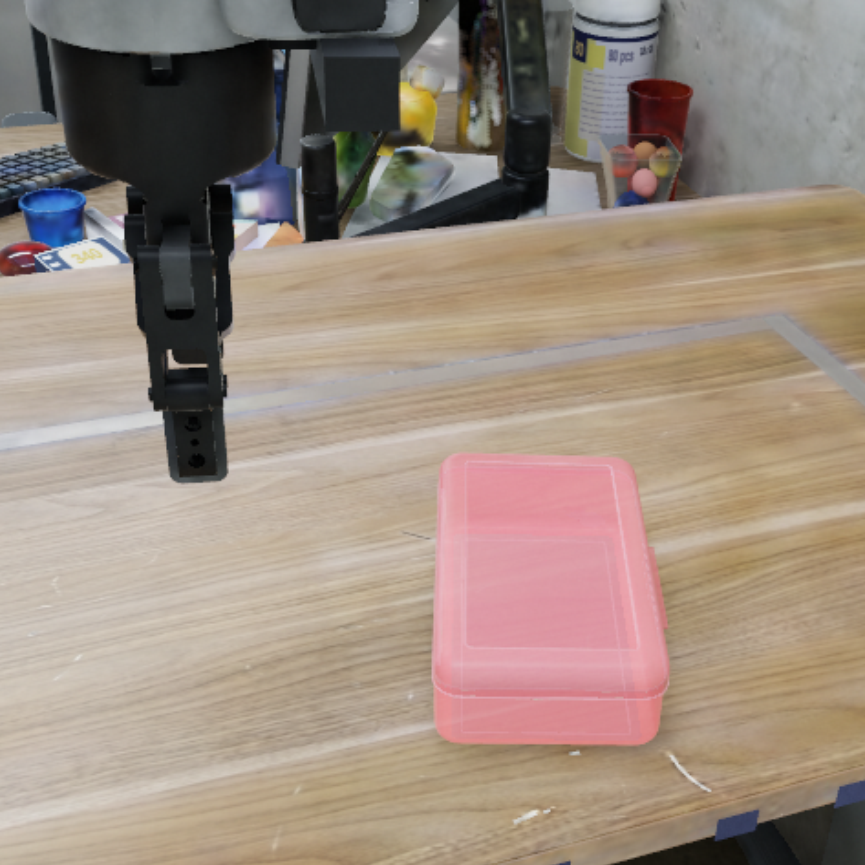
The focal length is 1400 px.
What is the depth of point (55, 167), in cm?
164.8
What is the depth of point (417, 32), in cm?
161.8
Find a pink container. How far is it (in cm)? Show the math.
Pixel: (518, 525)
Edges: (433, 598), (663, 598)
Size in the image = 663 - 433 = 230 px
Real size ≈ 12.4 cm
Depth = focal length · real size / size in the image = 1400 · 12.4 / 230 = 75.5 cm
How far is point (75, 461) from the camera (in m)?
0.937
